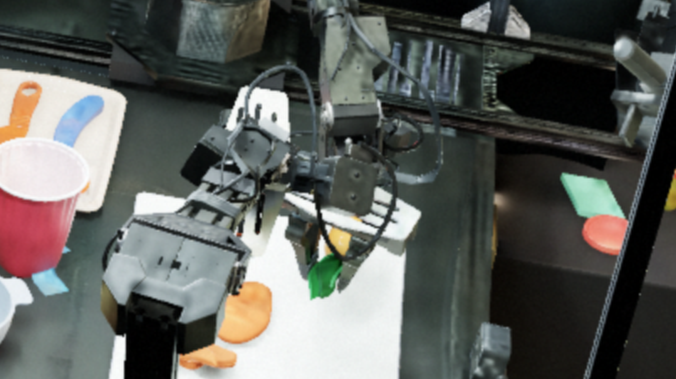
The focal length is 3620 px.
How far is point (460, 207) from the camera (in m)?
3.744
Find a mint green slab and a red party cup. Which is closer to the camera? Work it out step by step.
Mint green slab: at (586, 202), depth ~ 406.5 cm
Red party cup: at (22, 235), depth ~ 350.7 cm
Compare the depths: 350.7 < 406.5
Answer: red party cup
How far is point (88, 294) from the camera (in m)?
3.541
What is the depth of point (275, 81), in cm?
381.8
